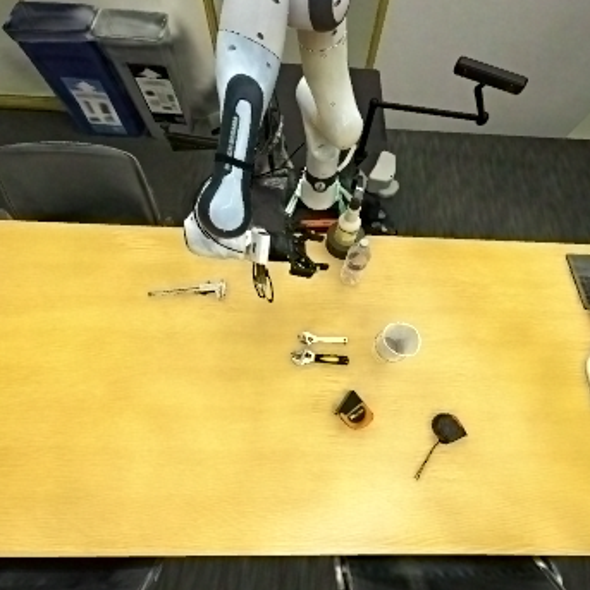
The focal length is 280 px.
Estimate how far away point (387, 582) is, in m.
0.63
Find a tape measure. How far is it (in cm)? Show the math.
Location: (348, 415)
Endpoints: (342, 400), (366, 424)
Span in pixels = √((366 − 342)² + (424 − 400)²) = 34 px
Physical span ≈ 8.5 cm
Distance = focal length × physical span / span in pixels = 280 × 8.5 / 34 = 70.0 cm
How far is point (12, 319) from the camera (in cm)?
81.3
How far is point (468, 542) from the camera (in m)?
0.67
